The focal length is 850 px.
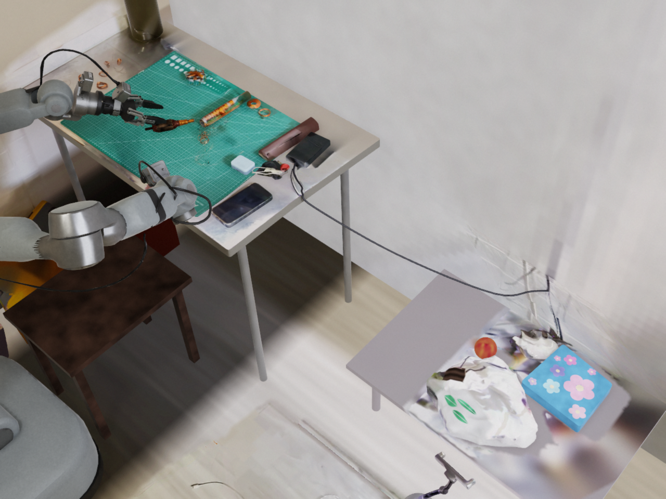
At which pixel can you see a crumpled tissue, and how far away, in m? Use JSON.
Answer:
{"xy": [535, 344], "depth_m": 2.491}

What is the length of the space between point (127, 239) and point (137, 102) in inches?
17.77

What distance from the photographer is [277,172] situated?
91.45 inches

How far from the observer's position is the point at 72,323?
8.001ft

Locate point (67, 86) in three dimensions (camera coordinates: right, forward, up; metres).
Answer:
(-0.719, 2.292, 0.442)

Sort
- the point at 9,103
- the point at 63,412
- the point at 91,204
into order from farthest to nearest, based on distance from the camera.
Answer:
the point at 63,412 → the point at 9,103 → the point at 91,204

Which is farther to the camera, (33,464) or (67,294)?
(67,294)

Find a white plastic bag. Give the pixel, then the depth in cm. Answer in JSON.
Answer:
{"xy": [485, 417], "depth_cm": 231.5}

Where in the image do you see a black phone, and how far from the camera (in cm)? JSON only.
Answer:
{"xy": [256, 200], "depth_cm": 226.1}

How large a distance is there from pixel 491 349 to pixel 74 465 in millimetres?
1227

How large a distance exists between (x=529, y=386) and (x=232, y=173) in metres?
1.029

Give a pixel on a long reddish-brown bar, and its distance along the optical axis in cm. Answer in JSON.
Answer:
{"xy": [270, 151], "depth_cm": 236.1}

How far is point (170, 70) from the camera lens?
2.666 meters

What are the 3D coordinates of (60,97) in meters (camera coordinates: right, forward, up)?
(-0.729, 2.262, 0.405)

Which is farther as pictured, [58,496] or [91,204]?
[58,496]

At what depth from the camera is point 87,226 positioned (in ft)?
5.054

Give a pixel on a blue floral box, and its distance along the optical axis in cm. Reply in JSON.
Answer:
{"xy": [579, 396], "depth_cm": 237.4}

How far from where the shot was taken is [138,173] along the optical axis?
7.738ft

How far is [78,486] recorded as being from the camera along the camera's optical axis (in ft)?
7.906

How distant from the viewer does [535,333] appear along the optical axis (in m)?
2.525

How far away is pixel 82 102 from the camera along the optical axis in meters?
2.300

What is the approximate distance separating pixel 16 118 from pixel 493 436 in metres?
1.536

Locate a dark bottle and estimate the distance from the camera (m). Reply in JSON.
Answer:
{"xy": [143, 28], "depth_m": 2.734}
